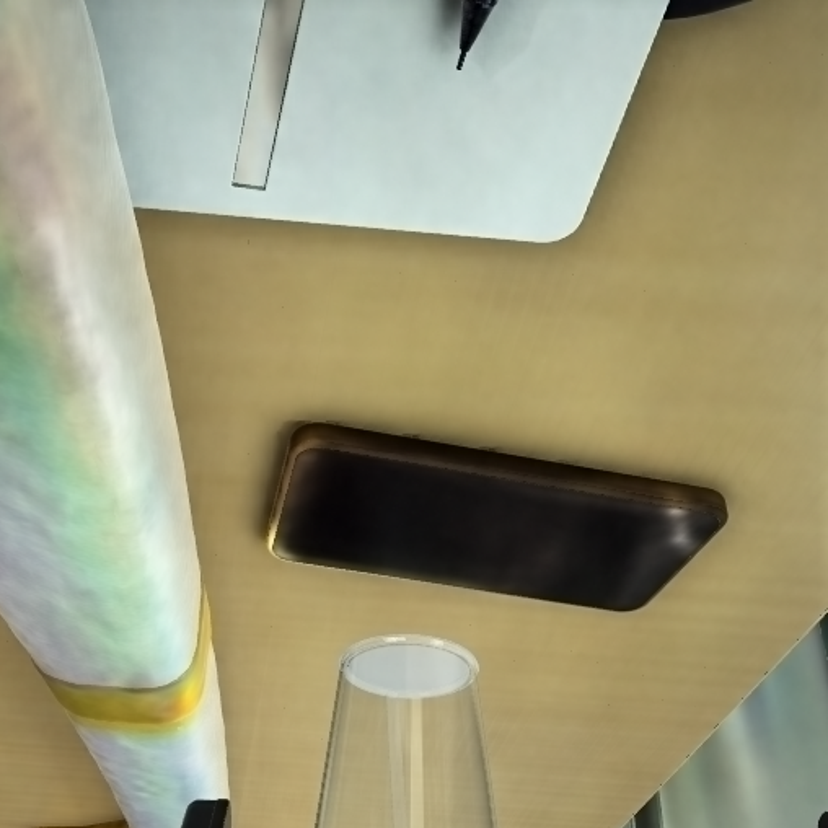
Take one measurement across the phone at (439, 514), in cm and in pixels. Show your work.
Real size ≈ 14.9 cm
Opposite edges: (277, 487), (692, 557)
Size in pixels = sqrt((692 - 277)^2 + (557 - 487)^2) = 421 px
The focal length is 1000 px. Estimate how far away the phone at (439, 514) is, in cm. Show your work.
Distance = focal length * real size / size in pixels = 1000 * 14.9 / 421 = 35.4 cm
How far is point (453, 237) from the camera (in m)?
0.254
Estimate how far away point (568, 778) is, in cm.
58.0
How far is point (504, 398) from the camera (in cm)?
30.4
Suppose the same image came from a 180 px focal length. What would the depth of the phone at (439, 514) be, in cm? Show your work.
Distance = focal length * real size / size in pixels = 180 * 14.9 / 421 = 6.4 cm
